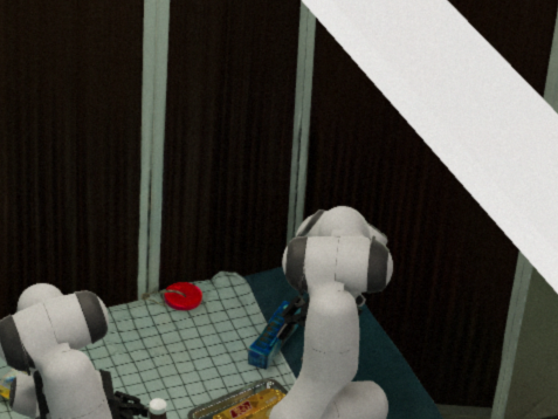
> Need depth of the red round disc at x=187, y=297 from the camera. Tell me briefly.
4.91 metres.
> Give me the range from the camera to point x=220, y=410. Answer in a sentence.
It's 4.63 metres away.
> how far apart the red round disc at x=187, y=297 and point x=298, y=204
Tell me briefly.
~0.43 metres
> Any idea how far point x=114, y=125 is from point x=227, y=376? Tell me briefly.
About 0.64 metres.
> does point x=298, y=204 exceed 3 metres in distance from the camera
yes
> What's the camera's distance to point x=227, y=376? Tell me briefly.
Looks like 4.72 metres.
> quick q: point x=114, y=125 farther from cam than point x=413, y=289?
no
